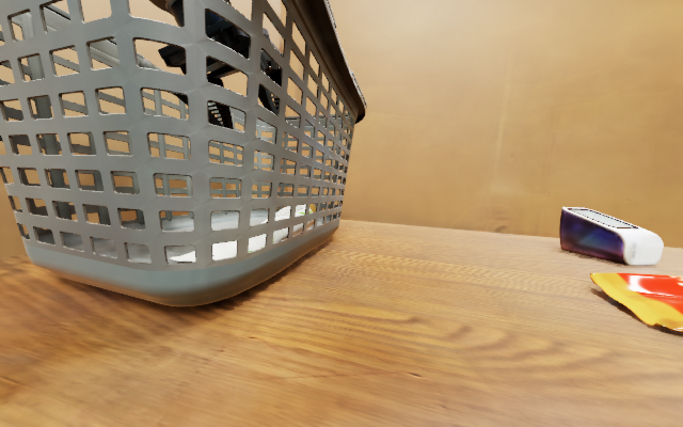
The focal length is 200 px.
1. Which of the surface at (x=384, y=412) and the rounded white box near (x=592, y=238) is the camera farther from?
the rounded white box near (x=592, y=238)
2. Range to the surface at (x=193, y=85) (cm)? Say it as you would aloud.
eleven centimetres
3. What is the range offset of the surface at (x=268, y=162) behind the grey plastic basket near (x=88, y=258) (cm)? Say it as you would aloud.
fifty-five centimetres
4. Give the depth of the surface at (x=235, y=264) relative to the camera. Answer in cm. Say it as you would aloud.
fifteen centimetres
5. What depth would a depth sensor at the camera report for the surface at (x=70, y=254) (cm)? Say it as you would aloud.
fifteen centimetres
